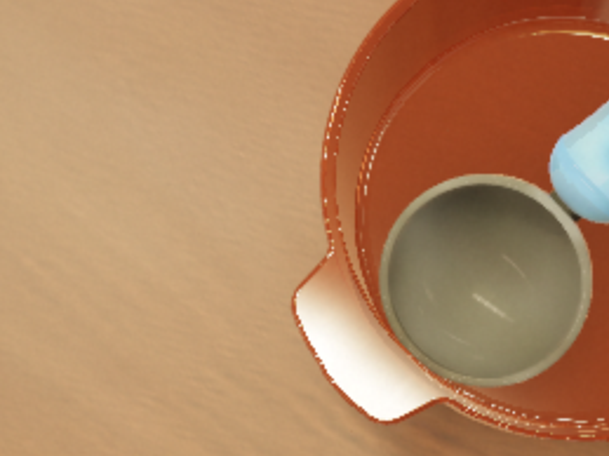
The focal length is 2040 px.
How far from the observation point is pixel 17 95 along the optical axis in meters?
0.378

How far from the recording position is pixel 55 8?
1.249 feet

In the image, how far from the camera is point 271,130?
37.5 centimetres

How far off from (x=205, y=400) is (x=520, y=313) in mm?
58

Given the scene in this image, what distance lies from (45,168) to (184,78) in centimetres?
3.0

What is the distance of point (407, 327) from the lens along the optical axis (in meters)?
0.358

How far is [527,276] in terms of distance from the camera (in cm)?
36.2

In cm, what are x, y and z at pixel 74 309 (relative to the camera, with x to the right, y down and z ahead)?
(-4.2, 1.5, 37.0)

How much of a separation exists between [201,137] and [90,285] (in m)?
0.034

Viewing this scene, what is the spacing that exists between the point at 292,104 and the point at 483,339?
5.6 centimetres

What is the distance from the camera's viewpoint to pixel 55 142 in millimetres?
376

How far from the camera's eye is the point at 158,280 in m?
0.371

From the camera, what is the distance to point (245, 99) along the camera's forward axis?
0.376m

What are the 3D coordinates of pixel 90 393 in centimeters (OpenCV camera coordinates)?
(-3.8, 3.0, 36.7)
